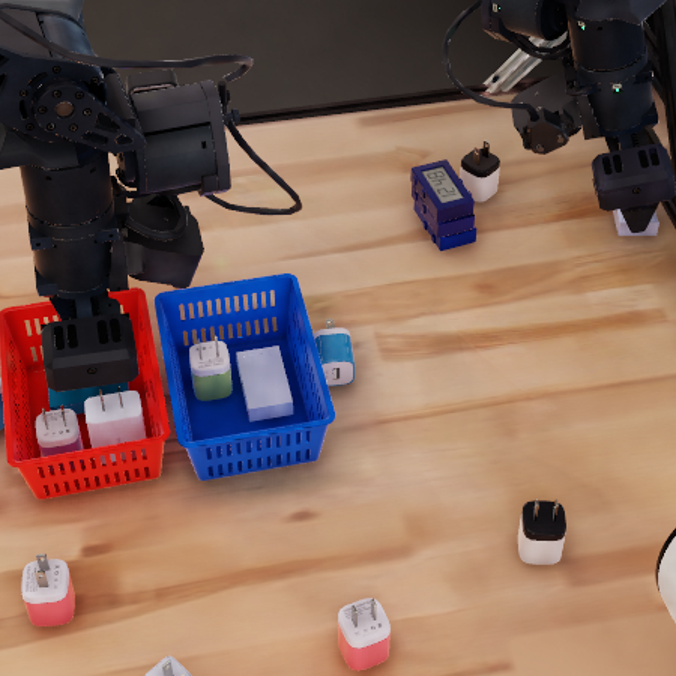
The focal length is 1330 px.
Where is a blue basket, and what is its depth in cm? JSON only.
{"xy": [292, 440], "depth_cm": 93.0}
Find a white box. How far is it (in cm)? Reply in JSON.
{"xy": [254, 373], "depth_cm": 100.0}
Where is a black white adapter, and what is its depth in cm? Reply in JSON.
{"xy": [540, 514], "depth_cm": 88.9}
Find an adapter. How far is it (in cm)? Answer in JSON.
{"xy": [212, 368], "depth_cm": 97.7}
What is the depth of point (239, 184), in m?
1.18
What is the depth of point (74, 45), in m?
0.79
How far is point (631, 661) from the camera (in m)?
0.85
